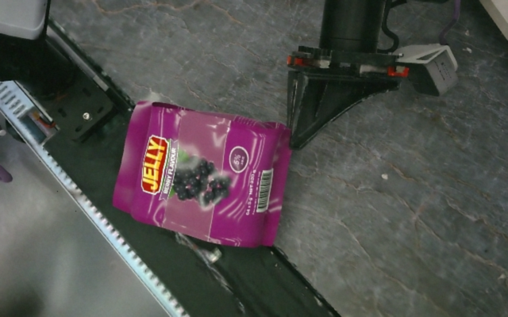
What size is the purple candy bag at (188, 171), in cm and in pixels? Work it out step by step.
Actual size ≈ 18.6 cm
Edges: (122, 158), (284, 190)
Size in the image = √((284 − 122)² + (190 − 158)²) = 165 px
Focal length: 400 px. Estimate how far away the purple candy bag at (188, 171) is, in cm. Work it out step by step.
Depth = focal length × actual size ÷ size in the image = 400 × 18.6 ÷ 165 = 45.1 cm
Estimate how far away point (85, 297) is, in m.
0.46
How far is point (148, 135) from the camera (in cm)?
42.2
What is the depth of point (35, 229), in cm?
49.0
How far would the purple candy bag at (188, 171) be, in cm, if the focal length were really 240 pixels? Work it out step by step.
Depth = focal length × actual size ÷ size in the image = 240 × 18.6 ÷ 165 = 27.1 cm
